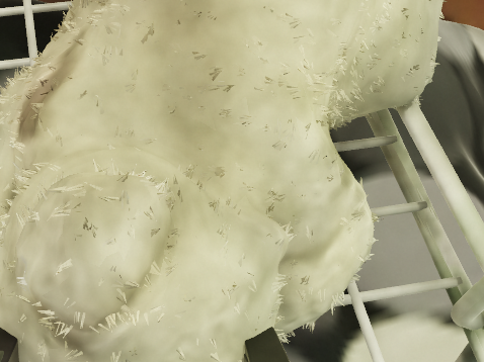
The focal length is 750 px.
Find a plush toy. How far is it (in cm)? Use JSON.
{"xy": [156, 235], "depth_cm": 12.0}
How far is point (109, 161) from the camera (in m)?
0.139
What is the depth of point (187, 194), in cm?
13.4
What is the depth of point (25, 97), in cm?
17.1
